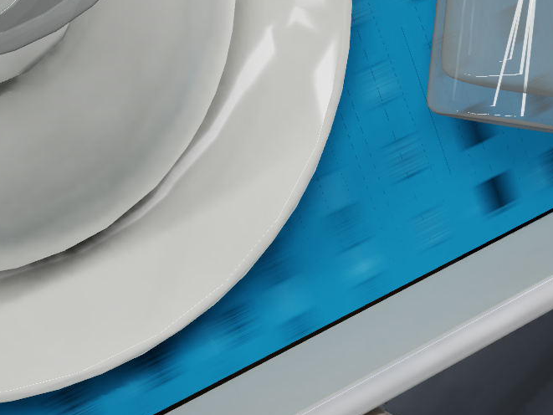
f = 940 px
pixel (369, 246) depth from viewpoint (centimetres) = 22.6
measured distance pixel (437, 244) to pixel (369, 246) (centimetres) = 1.8
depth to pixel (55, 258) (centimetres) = 19.4
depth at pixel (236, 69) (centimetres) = 20.1
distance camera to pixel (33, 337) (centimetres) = 18.8
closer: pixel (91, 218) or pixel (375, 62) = pixel (91, 218)
